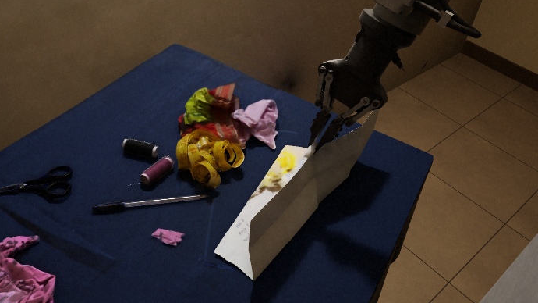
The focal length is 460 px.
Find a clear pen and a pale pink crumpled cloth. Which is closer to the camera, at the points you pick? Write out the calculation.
Clear pen: at (182, 199), depth ~ 66.8 cm
Pale pink crumpled cloth: at (256, 122), depth ~ 77.2 cm
Depths: 66.8 < 77.2
Closer to the camera: clear pen
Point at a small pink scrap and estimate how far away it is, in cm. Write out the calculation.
Pixel: (171, 238)
Edge pixels: (153, 232), (182, 240)
Size in pixels = sqrt((182 - 153)**2 + (240 - 232)**2) = 30 px
Actual size ~ 4.0 cm
Distance from the camera = focal length * actual size / size in pixels = 460 * 4.0 / 30 = 61.3 cm
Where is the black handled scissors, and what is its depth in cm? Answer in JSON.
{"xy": [45, 178], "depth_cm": 67.1}
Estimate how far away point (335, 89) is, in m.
0.58
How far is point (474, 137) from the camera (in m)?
2.08
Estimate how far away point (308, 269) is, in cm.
60.7
